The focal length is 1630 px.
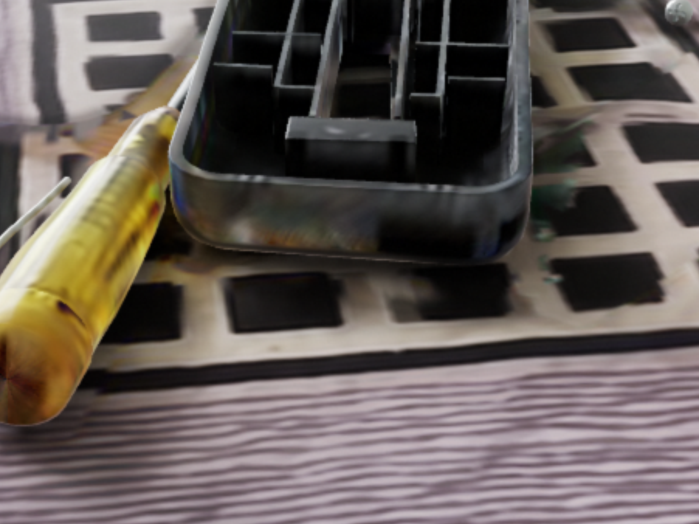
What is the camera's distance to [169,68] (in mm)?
288

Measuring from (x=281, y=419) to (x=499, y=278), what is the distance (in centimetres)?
4.5

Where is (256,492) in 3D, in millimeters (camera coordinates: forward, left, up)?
(187, 11, -26)

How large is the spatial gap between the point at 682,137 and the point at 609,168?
0.02 m

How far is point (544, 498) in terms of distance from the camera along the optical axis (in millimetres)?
187

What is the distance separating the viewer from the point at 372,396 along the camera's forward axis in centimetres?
20.4

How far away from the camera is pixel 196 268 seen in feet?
0.75

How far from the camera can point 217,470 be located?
0.623ft

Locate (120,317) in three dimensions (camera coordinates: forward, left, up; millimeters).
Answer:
(218, 31, -7)

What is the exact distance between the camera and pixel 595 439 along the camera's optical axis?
19.8 centimetres

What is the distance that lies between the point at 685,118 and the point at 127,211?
102 millimetres

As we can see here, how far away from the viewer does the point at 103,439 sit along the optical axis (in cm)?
19.4

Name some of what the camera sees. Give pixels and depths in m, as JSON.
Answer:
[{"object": "yellow screwdriver", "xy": [45, 360], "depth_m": 0.189}]

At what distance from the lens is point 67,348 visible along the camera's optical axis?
7.52 inches
